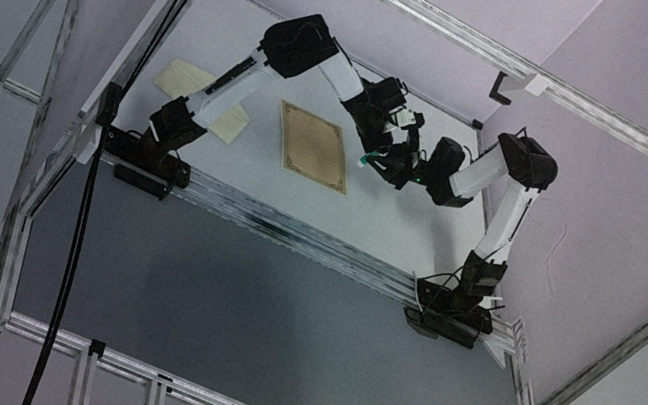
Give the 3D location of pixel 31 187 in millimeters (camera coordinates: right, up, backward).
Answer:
(-553, 28, -2465)

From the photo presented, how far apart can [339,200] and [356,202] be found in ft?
0.17

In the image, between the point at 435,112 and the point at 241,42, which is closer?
the point at 241,42

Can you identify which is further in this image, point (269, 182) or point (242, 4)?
point (242, 4)

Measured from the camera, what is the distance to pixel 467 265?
2.86 metres

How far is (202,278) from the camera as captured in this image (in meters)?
2.57

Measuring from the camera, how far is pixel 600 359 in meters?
2.70

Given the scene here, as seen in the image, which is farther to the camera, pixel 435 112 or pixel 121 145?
pixel 435 112

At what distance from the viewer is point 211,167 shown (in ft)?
9.21

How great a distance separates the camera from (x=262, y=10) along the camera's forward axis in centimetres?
333.6

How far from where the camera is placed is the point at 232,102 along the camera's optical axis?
102.00 inches

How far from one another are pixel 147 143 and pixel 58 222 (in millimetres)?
276

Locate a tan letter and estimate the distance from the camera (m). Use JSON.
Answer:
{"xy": [316, 153], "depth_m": 3.059}

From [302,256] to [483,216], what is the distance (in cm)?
69.6

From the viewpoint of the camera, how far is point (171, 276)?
99.44 inches

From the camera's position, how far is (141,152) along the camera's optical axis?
2636 mm

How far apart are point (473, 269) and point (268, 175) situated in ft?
1.64

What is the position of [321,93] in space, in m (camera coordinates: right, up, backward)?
(-0.007, 0.272, -3.248)
